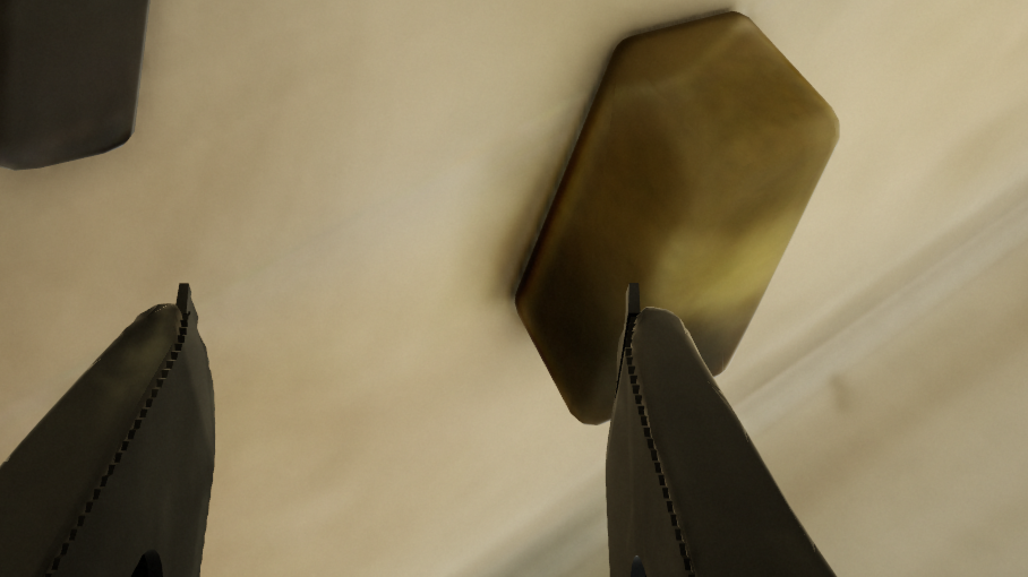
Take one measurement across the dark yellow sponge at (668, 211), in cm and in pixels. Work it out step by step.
True size ≈ 8.9 cm
Edges: (570, 413), (759, 28)
Size in the image = √((759 - 570)² + (413 - 28)²) = 429 px
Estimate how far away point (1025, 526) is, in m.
0.408
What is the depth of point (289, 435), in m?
0.250
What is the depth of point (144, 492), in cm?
8.3
